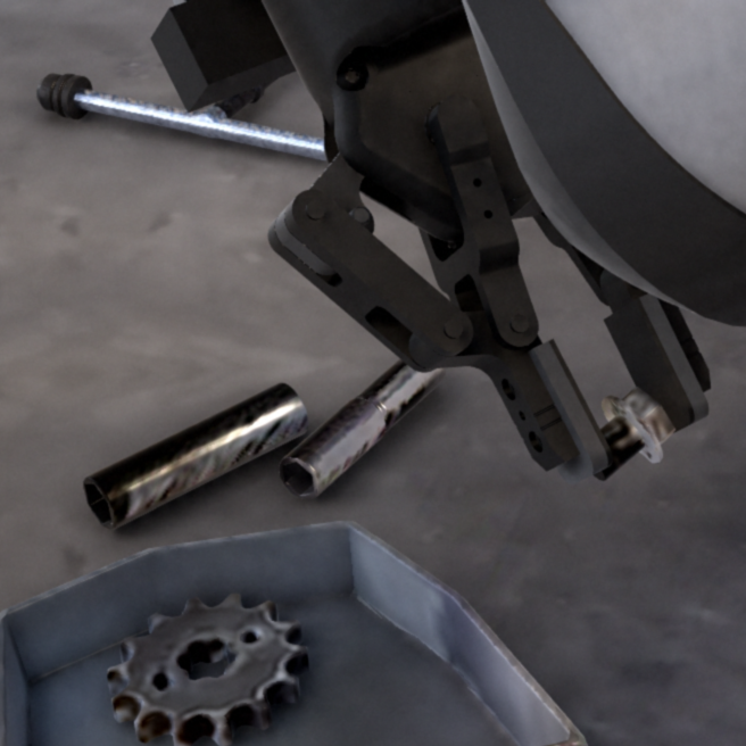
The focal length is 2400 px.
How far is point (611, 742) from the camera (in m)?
0.678
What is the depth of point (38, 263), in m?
0.912
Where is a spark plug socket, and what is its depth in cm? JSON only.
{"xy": [174, 472], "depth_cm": 77.2}
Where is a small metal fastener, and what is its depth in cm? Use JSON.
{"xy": [635, 430], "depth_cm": 66.1}
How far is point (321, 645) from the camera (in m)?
0.705
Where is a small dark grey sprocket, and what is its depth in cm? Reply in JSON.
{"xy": [176, 704], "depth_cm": 67.4}
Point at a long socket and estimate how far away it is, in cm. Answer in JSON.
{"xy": [355, 416], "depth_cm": 78.8}
